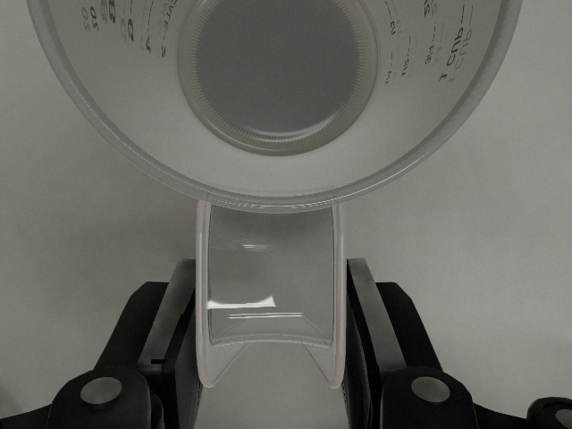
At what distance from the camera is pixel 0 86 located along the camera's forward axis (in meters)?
0.17

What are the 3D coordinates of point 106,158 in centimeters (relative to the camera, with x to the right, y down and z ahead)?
(-6.0, -1.9, 17.7)

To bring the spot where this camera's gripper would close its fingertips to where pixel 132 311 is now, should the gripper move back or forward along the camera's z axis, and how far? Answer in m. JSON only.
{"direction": "back", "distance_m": 0.019}

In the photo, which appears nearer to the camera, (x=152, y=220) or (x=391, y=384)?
(x=391, y=384)

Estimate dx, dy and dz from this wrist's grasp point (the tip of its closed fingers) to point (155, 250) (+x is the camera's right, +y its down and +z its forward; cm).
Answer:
(-4.2, -0.4, 6.3)

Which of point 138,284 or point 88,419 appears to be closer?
point 88,419

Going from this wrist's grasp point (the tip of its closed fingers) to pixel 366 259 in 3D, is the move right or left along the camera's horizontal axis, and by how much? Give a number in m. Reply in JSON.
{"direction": "right", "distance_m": 0.030}

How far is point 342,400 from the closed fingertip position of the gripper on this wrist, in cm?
8.6

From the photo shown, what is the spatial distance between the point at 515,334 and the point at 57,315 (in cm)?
15.8

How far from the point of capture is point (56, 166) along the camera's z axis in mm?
177

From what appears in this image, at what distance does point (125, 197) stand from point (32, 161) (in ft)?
0.11

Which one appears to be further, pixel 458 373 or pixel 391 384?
pixel 458 373

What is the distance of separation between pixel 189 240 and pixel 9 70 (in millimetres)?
81

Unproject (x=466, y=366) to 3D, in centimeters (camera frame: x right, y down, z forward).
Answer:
(6.3, 5.3, 18.4)

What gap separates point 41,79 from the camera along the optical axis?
17.4 cm

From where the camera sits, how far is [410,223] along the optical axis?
180 millimetres

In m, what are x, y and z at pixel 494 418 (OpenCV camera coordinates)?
(0.029, 0.029, 0.074)

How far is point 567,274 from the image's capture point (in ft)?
0.60

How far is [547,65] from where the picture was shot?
0.575ft

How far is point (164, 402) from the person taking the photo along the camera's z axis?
0.266 feet

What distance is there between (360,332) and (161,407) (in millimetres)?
33

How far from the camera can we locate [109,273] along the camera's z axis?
0.592 ft

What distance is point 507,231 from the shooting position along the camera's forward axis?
180 mm

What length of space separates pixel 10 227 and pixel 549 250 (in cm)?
18.3
